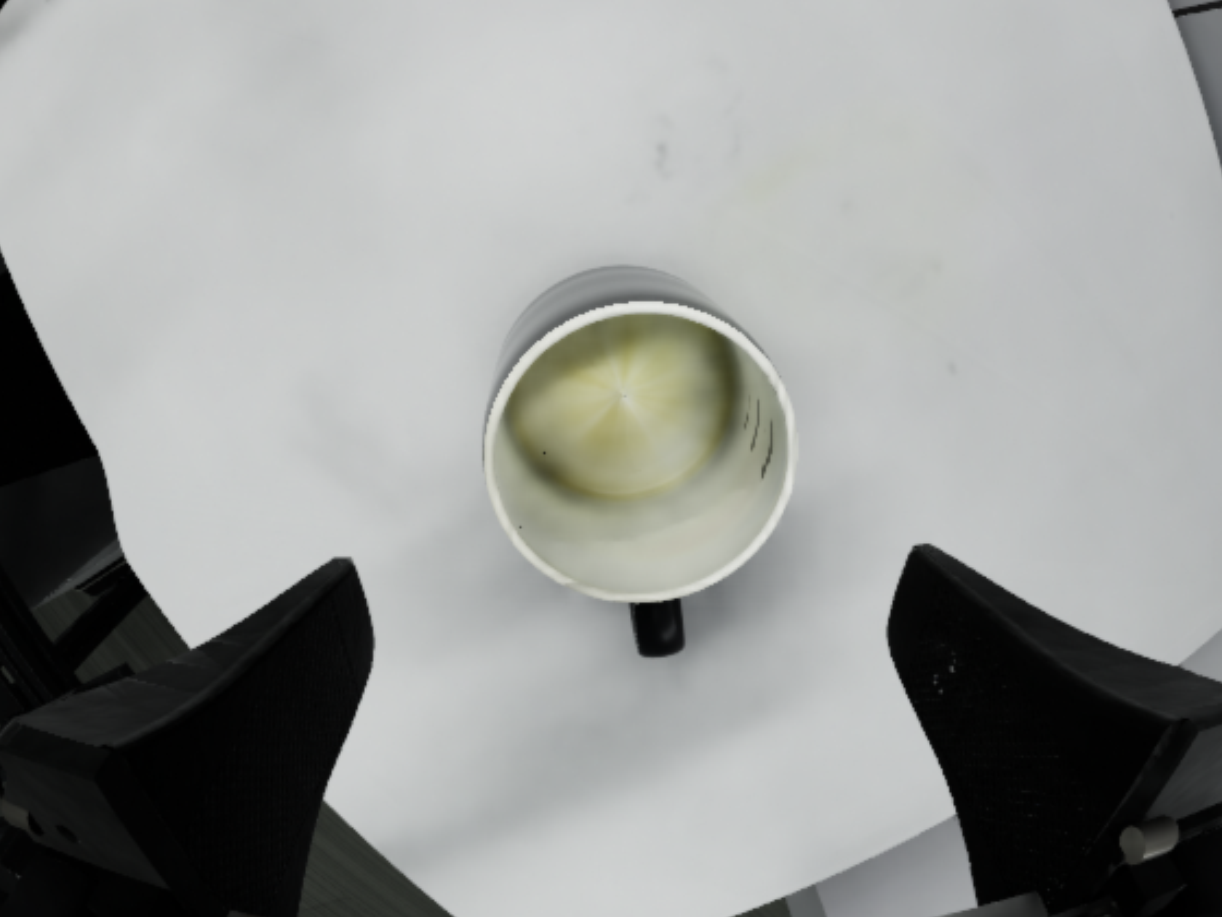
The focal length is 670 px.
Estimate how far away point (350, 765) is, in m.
0.309
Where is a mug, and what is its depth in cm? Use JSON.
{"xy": [668, 439], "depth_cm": 25.5}
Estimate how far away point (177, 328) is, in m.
0.233
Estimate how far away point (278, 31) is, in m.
0.199
